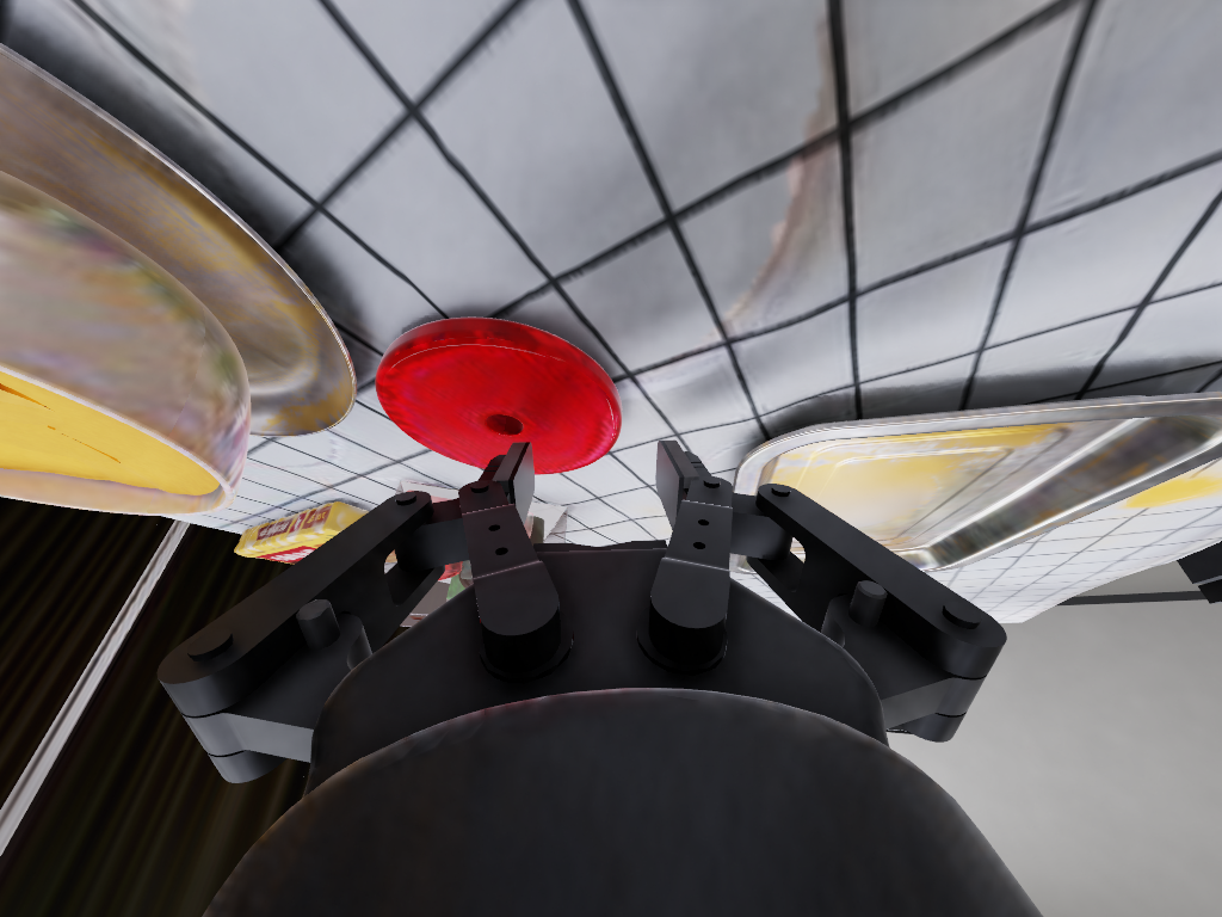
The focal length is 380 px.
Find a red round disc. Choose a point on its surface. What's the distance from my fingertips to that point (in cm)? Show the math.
Where the fingertips would meet: pixel (595, 467), depth ≈ 15.4 cm
Red round disc: pixel (500, 402), depth ≈ 14.8 cm
Forward = object depth − fingertip depth = 14.8 − 15.4 = -0.6 cm
Right of the fingertips ≈ -3.6 cm
Down from the fingertips ≈ -2.5 cm
Distance = √(forward² + right² + down²) = √((-0.6)² + (-3.6)² + (-2.5)²) = 4.4 cm
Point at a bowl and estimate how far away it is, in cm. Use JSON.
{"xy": [130, 359], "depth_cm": 8.3}
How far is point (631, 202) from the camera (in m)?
0.096
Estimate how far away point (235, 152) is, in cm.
8.8
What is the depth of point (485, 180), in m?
0.092
